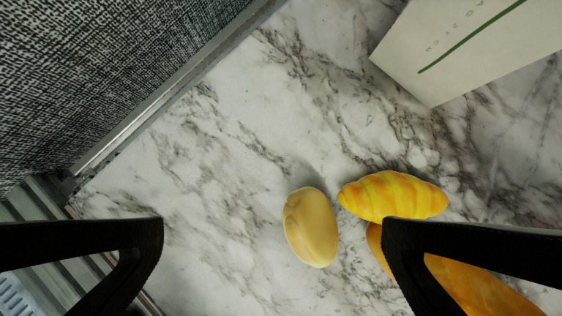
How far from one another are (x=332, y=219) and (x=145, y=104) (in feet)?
1.074

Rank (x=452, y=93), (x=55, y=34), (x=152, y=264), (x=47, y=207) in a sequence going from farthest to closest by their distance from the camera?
(x=47, y=207) → (x=452, y=93) → (x=55, y=34) → (x=152, y=264)

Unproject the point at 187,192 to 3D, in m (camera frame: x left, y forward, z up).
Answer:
(0.122, 0.254, -0.045)

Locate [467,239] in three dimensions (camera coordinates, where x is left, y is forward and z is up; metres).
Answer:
(-0.039, 0.041, -0.017)

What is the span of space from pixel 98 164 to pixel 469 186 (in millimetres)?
544

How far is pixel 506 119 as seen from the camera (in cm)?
26.4

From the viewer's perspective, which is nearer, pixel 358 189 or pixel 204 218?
pixel 358 189

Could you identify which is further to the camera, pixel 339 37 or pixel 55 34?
pixel 339 37

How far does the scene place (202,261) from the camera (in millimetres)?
244

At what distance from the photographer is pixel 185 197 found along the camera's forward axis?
0.832 feet

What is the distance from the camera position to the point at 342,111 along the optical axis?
0.266 metres

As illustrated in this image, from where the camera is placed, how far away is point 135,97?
29.9 cm

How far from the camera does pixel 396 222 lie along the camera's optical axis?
6.4 cm

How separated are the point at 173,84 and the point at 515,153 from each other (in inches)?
19.80

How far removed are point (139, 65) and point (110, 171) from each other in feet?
0.489

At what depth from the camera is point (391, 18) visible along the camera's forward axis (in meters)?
0.282

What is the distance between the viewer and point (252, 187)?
10.03 inches
